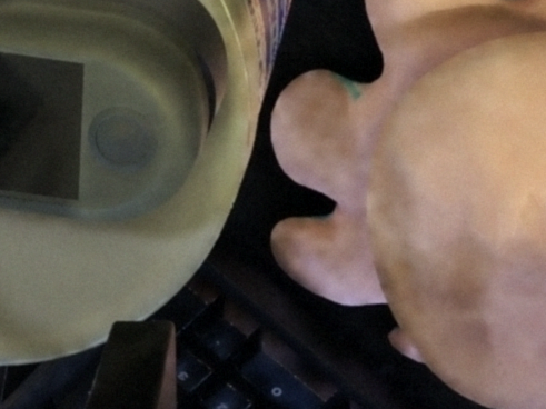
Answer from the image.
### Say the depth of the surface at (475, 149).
36.4 centimetres

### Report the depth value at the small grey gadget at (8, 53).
20.3 centimetres

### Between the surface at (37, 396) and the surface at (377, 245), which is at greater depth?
The surface at (37, 396)

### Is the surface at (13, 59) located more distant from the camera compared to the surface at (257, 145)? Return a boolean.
False

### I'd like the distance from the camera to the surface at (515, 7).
41.2 centimetres

